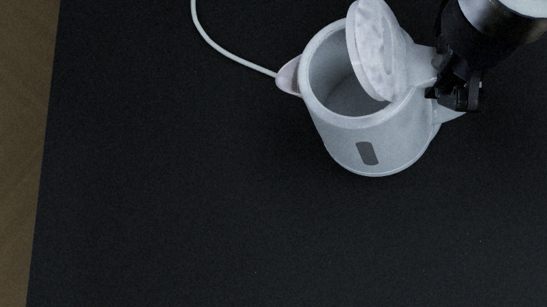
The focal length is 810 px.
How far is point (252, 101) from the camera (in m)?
1.037
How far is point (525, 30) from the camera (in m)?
0.623
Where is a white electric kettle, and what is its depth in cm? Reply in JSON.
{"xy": [367, 79], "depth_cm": 71.9}
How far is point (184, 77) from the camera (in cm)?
107.1
